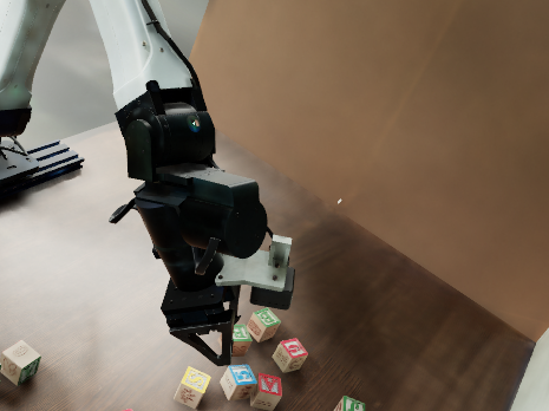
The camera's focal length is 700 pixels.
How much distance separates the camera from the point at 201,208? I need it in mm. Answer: 622 mm.
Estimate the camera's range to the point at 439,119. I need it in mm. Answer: 1192 mm.
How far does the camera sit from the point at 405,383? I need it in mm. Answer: 999 mm.
